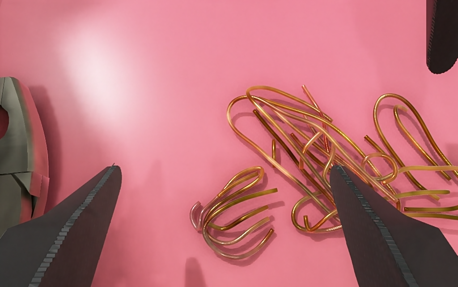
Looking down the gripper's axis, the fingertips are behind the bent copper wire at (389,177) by 17 mm.
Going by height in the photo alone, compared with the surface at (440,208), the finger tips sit higher.
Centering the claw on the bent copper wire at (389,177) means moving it 64 mm to the right and 18 mm down.
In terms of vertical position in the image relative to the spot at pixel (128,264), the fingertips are further up.
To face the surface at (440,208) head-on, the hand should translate 87 mm to the right and 31 mm down.
